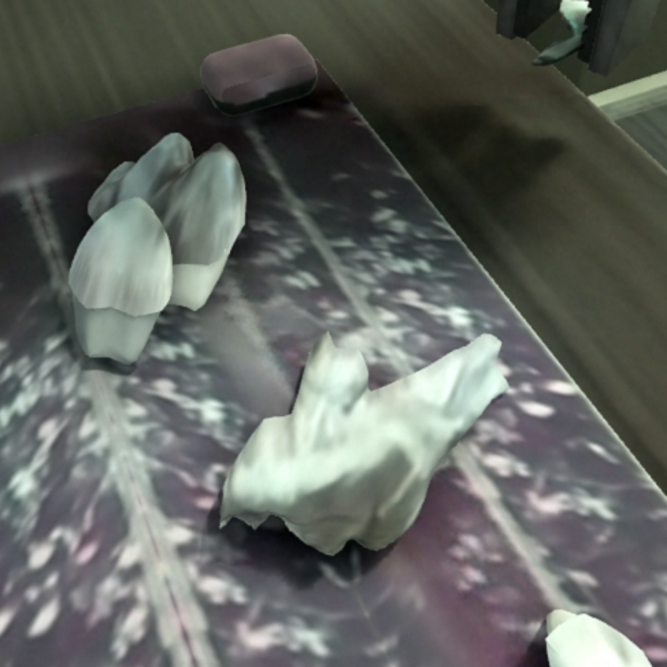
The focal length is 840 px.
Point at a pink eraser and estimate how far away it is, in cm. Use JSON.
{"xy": [240, 82], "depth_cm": 21.7}
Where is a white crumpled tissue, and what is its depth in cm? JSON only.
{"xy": [377, 438], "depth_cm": 15.2}
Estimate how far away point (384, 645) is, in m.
0.137
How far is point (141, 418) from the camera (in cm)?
16.6
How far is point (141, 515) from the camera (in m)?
0.153
